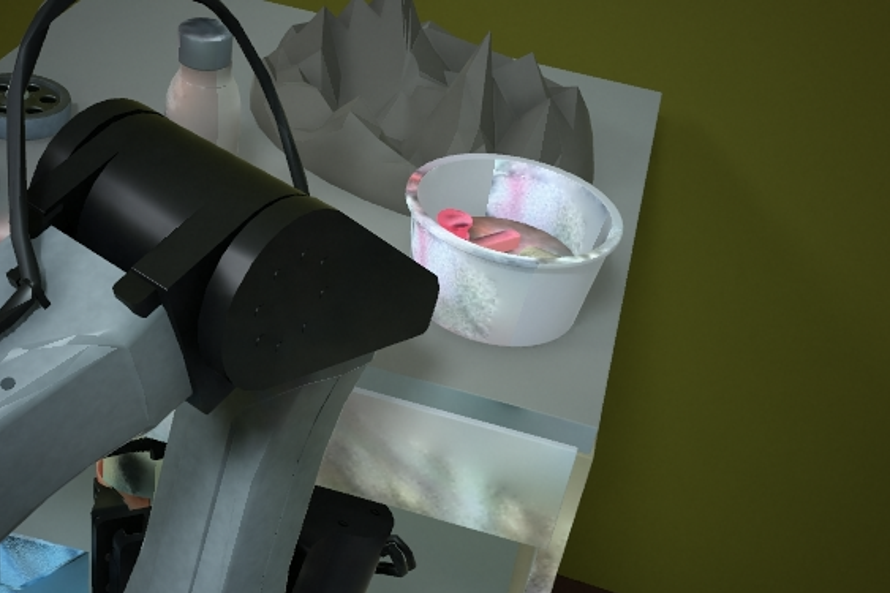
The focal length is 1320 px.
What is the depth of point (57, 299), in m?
0.38
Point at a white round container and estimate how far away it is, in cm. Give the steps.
Location: (561, 198)
Edge pixels: (411, 249), (612, 249)
Apparent size = 612 - 411 = 201 px
True size ≈ 8.5 cm
Depth = focal length * true size / apparent size = 1320 * 8.5 / 201 = 55.8 cm
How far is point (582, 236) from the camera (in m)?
0.59
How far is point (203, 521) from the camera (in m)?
0.50
